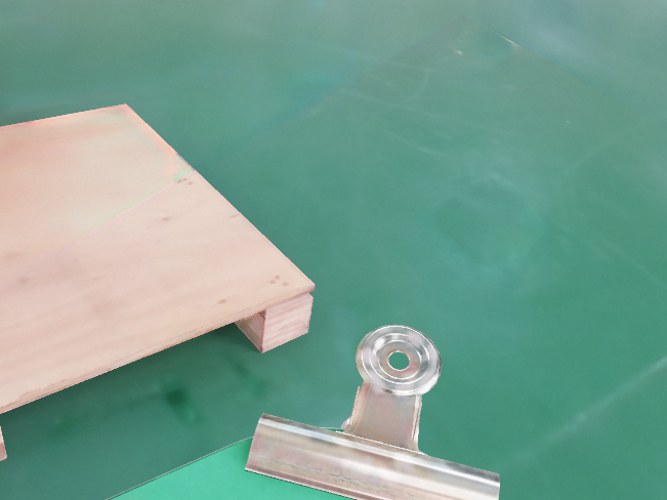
How far is the silver binder clip at (x=381, y=442) from where the picture was taken in inches? Return JSON.
=> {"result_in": 8.9}
Can you measure the silver binder clip at (x=381, y=442) to the spot at pixel (x=185, y=372) in inches? Return JSON.
=> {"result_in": 37.3}
Please give distance of the spot at pixel (x=106, y=457) from the spot at pixel (x=608, y=473). Use inches. Return JSON.
=> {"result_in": 28.0}
Could you estimate how far the spot at pixel (x=608, y=473) is from the camera in inches? Return JSON.
=> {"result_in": 42.7}
